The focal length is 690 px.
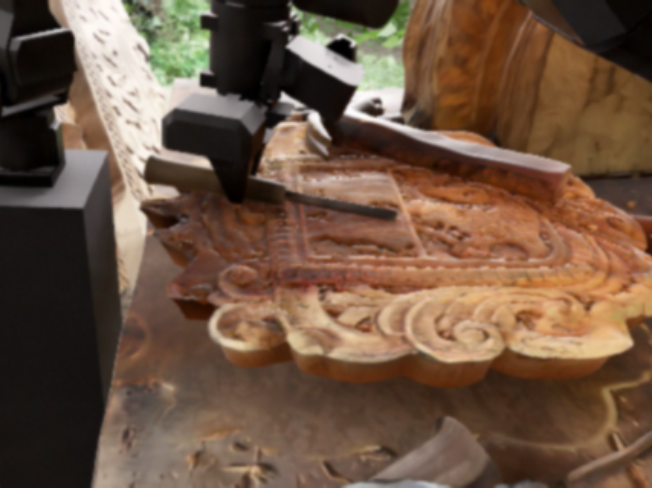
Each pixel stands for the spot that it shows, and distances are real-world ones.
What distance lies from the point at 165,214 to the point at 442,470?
0.939ft

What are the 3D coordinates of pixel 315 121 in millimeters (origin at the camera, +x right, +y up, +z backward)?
(-10, 117, -654)

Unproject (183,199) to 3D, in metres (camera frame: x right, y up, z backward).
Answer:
(-0.115, 0.037, -0.556)

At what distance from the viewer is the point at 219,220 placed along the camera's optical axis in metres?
0.528

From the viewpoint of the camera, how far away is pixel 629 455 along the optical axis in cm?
43.9

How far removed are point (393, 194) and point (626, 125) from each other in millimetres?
351

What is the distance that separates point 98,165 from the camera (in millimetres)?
746

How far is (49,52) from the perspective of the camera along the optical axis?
0.622m

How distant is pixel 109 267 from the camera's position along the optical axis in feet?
2.640

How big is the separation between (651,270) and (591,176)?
319mm

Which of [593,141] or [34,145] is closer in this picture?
[34,145]

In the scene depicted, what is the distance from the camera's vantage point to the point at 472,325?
0.437 metres

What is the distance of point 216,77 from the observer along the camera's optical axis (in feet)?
1.609

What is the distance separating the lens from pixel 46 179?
68.7cm

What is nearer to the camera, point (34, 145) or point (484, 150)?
point (484, 150)

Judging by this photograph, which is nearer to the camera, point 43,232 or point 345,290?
point 345,290

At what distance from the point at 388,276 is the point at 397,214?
9.2cm

